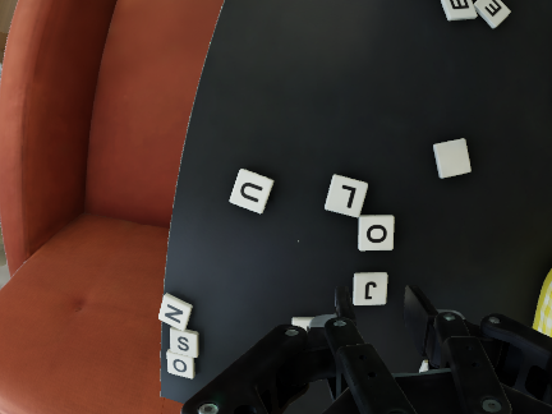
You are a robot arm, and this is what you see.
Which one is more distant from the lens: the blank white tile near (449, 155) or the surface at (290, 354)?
blank white tile near (449, 155)
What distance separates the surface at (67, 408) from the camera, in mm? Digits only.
312
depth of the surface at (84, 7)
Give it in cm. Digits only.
51.8
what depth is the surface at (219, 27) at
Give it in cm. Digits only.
16.6
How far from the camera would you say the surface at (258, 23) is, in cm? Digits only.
16.3
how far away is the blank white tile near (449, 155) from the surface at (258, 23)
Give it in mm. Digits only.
125
